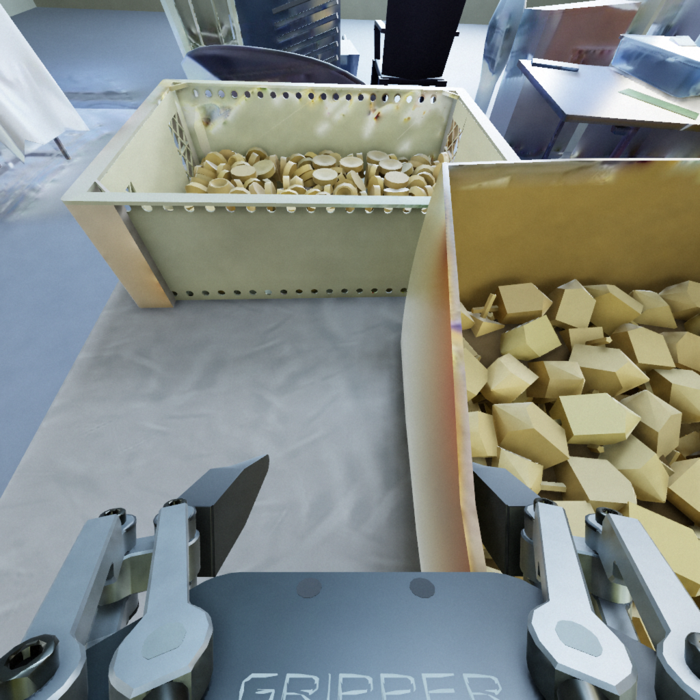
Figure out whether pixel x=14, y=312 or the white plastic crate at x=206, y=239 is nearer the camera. The white plastic crate at x=206, y=239 is the nearer one.
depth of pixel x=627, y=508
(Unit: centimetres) The camera is 18.8 centimetres from pixel x=627, y=508.
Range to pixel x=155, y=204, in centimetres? Maybe 27.3 centimetres.
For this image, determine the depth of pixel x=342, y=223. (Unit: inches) About 12.3 inches.
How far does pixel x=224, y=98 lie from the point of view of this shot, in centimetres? Its depth is about 46.5 centimetres.
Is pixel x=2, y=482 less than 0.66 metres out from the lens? No
